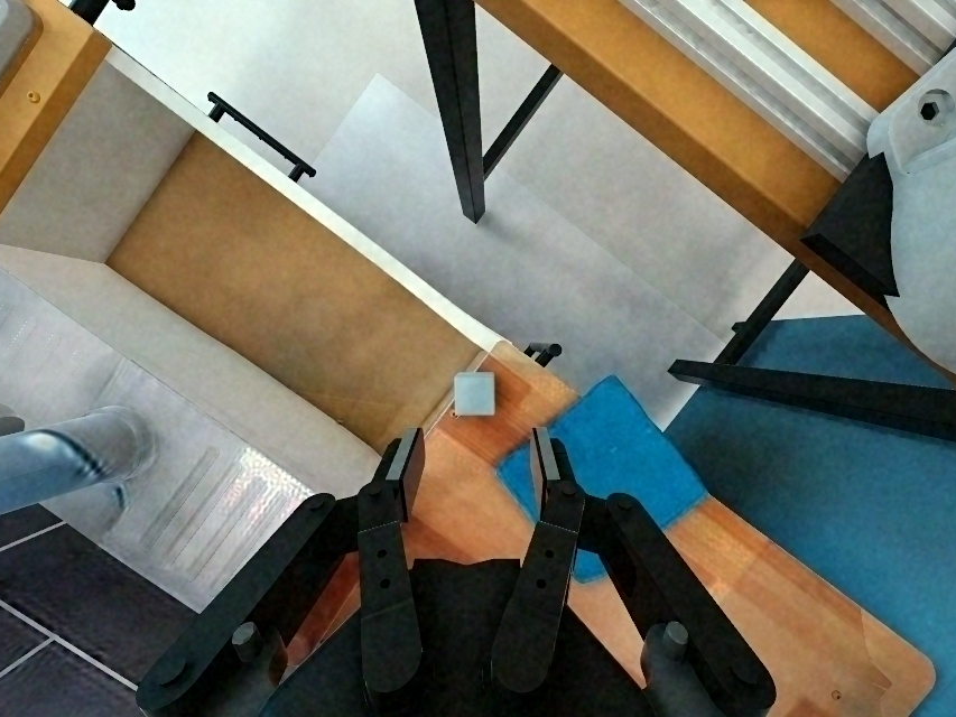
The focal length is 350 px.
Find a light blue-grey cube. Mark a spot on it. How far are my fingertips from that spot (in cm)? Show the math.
Where the fingertips would meet: pixel (476, 449), depth ≈ 16.7 cm
Light blue-grey cube: pixel (470, 398), depth ≈ 21.0 cm
Forward = object depth - fingertip depth = 21.0 - 16.7 = 4.3 cm
Right of the fingertips ≈ -0.6 cm
Down from the fingertips ≈ -1.8 cm
Straight-line distance = √(forward² + right² + down²) = √(4.3² + (-0.6)² + (-1.8)²) = 4.7 cm
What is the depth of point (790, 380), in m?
0.463
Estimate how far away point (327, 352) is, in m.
0.335
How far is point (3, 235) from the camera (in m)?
0.247
